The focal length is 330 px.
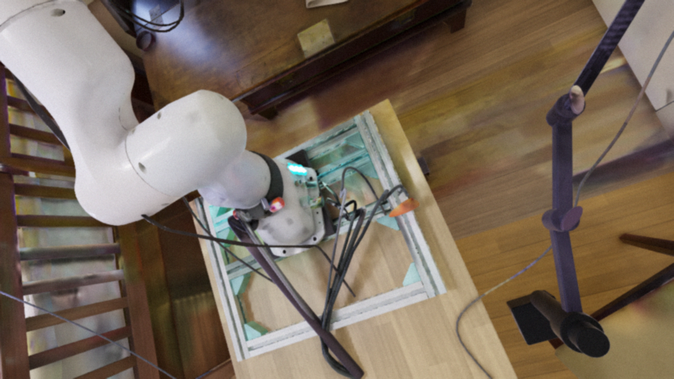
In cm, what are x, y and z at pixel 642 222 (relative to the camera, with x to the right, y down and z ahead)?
(108.6, 11.8, 118.2)

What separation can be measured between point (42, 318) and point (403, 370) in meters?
1.024

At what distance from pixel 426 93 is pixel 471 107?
0.670ft

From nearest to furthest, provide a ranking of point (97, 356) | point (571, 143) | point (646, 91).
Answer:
point (571, 143) → point (97, 356) → point (646, 91)

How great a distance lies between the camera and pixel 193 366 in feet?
4.617

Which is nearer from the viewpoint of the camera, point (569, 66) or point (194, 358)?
point (569, 66)

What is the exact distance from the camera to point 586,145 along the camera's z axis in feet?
4.141

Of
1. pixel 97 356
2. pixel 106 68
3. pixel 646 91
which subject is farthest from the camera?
pixel 646 91

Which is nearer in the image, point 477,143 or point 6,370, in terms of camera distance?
point 6,370

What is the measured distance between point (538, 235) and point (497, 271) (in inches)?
8.18

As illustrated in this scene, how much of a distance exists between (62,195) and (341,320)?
105.8cm

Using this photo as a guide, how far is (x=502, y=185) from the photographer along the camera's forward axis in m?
1.344

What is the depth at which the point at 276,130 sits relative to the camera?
5.657 ft

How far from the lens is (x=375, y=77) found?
1.573 m

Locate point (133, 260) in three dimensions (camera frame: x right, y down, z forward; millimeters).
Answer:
(-782, 275, 1279)

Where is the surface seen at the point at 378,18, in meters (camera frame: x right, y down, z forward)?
(0.091, -0.381, 0.737)

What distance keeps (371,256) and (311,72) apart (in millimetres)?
973

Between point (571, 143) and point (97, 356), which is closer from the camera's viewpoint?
point (571, 143)

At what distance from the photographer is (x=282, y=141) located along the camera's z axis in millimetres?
1707

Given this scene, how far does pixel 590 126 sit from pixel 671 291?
71.1 cm

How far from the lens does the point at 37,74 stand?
0.357 metres

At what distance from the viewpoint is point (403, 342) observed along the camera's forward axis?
69.4cm

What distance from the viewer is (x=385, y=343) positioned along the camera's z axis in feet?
2.314
